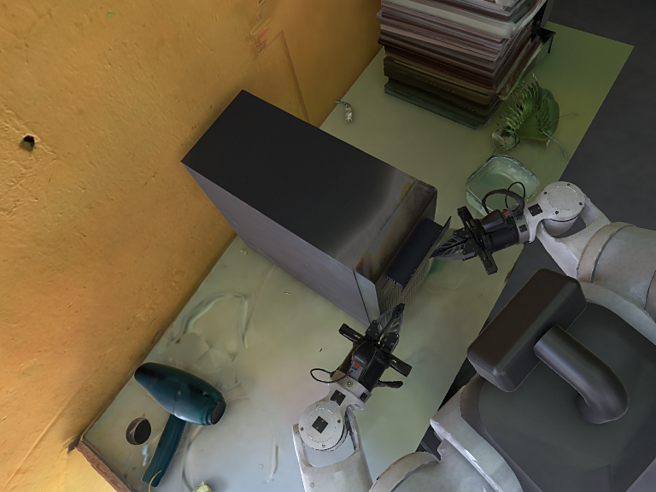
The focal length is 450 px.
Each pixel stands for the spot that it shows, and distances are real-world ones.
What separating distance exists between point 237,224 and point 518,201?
1.892ft

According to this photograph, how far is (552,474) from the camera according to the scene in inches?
16.74

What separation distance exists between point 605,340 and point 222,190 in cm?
62.4

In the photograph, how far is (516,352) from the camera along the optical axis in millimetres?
406

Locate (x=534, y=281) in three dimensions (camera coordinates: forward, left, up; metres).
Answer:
(0.444, -0.203, -0.035)

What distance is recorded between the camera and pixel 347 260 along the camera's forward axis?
2.333 feet

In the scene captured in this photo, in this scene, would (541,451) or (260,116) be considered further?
(260,116)

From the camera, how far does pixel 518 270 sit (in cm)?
180.8

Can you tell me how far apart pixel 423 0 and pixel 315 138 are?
44.5cm

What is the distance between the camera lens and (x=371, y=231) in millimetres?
723

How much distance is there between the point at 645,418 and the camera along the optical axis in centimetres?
43.0

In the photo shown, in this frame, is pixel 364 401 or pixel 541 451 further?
pixel 364 401

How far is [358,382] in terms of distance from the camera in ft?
2.539

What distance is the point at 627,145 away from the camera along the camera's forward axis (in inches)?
77.29

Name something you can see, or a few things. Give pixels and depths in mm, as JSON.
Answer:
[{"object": "dark computer tower", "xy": [308, 227], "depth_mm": 745}, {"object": "dark teal hair dryer", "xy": [182, 388], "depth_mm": 959}, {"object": "green fan leaf plant", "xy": [536, 117], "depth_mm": 1117}, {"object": "small transparent jar", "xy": [500, 136], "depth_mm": 1132}]

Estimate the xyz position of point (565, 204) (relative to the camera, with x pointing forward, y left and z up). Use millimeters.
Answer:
(822, -433, 76)

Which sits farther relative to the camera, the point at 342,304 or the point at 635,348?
the point at 342,304

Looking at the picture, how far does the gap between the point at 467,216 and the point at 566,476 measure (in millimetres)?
556
